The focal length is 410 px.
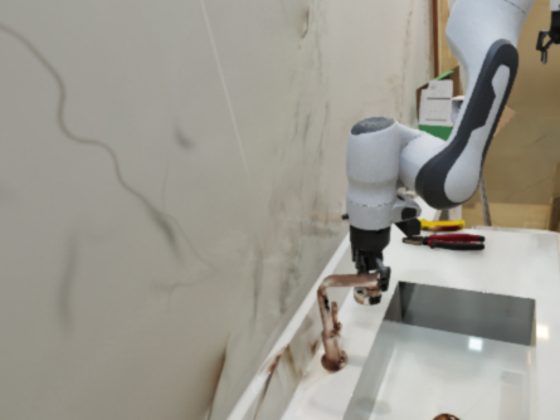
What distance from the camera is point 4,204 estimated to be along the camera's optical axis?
33.5cm

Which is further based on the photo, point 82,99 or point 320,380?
point 320,380

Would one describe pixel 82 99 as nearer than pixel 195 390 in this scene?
Yes

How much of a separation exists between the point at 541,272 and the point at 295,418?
23.98 inches

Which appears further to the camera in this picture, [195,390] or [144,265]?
[195,390]

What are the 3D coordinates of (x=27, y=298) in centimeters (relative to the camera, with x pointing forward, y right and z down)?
(35.2, -20.3, 7.2)

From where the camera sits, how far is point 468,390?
30.91 inches

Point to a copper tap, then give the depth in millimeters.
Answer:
[330,361], 748 millimeters

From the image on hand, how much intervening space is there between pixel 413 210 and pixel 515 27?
317mm

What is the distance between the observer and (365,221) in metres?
0.679

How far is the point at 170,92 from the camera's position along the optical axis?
0.469 m

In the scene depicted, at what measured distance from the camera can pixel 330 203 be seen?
865 mm

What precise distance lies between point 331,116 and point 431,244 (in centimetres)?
42.0

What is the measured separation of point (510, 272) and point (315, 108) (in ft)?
1.845

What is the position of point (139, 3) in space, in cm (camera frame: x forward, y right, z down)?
(42.8, -13.9, -20.7)

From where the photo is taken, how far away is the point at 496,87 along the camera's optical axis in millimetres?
561

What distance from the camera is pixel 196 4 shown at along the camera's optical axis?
19.56 inches

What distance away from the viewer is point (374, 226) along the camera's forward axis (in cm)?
67.9
